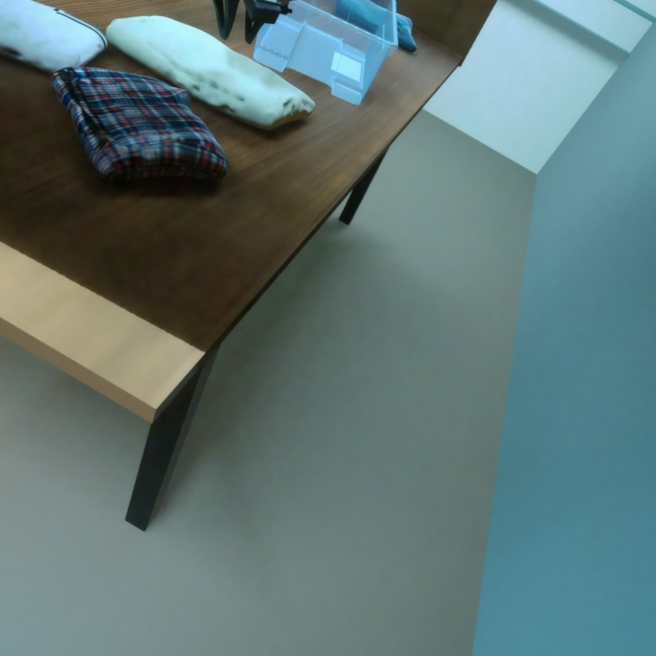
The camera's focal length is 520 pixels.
Q: From this vantage point, how far off is the spot at (x=374, y=87)? (in centimeters) Roughly is fine. Format: JSON
A: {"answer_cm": 121}
Q: Can you estimate how far the spot at (x=374, y=87) is from the folded cream cloth at pixel (x=244, y=83)? (in centimeters) Roughly is fine. Format: JSON
A: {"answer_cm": 47}
Q: Compute the depth of the folded cream cloth at pixel (x=244, y=83) in camera coordinates. (in centimeters) Roughly is fine. Format: JSON
A: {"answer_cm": 84}
Q: Which is nearer to the camera, would you say: the spot at (x=213, y=11) or the spot at (x=227, y=195)? Format: JSON
A: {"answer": "spot at (x=227, y=195)"}
Q: Report the depth value at the spot at (x=283, y=221). (in centimeters) Roughly is fine. Format: JSON
A: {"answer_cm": 72}
Q: does the spot at (x=250, y=102) exceed 200cm in distance from the camera
Format: JSON
A: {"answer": false}
